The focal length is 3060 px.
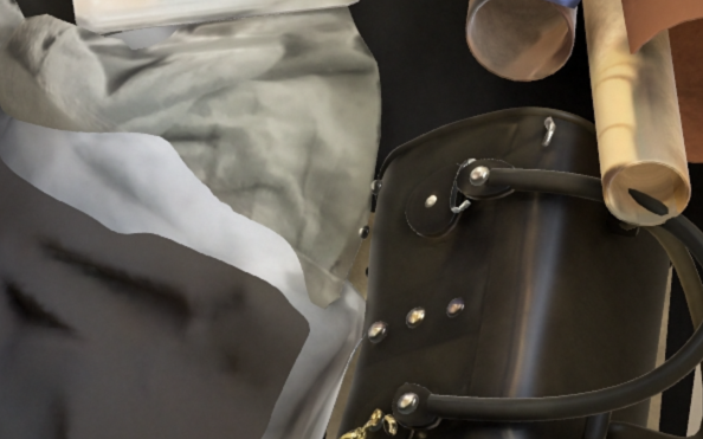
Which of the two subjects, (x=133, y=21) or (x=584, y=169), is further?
(x=133, y=21)

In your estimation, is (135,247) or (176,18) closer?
(135,247)

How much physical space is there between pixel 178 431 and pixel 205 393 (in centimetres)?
3.0

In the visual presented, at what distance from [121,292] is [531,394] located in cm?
29.8

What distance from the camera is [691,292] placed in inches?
70.52

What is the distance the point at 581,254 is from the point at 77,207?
0.350 meters

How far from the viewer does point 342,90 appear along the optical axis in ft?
6.424

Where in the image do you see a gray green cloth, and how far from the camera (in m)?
(268,148), 1.929 m

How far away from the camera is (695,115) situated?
184.1 cm

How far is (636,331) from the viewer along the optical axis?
1.808 metres

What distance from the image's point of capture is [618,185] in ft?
5.667

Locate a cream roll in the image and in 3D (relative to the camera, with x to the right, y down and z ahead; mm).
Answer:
[642,78], at (165, -80, 1739)

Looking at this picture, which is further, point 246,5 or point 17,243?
point 246,5

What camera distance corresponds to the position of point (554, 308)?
1.734 metres

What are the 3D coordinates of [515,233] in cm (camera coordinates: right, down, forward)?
(9.4, 0.8, 175.9)

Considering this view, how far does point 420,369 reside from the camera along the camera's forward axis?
5.734 ft

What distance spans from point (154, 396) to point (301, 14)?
0.982 ft

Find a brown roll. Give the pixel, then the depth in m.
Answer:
(498, 28), 1.818 m

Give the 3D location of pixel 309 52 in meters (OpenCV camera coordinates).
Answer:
(-0.027, -0.108, 1.974)

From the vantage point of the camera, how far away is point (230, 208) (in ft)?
6.300
